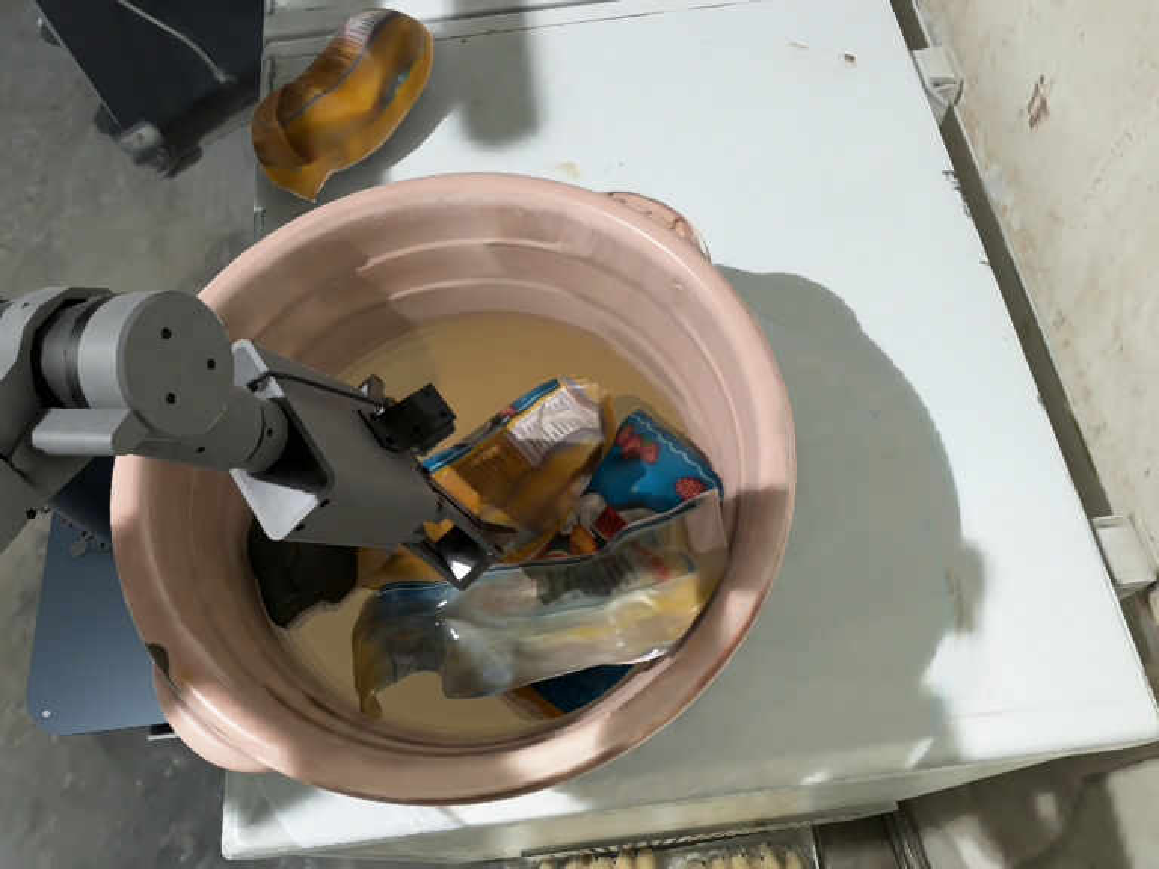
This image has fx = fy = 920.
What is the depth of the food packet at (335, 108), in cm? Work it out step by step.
Physical size ≈ 20.3 cm
Edge pixels: (266, 174), (424, 25)
Size in pixels = √((424 − 266)² + (174 − 25)²) = 217 px
Depth = focal length × physical size / size in pixels = 920 × 20.3 / 217 = 86.1 cm
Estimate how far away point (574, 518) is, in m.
0.618
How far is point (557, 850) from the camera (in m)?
1.153
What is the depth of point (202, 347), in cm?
28.8
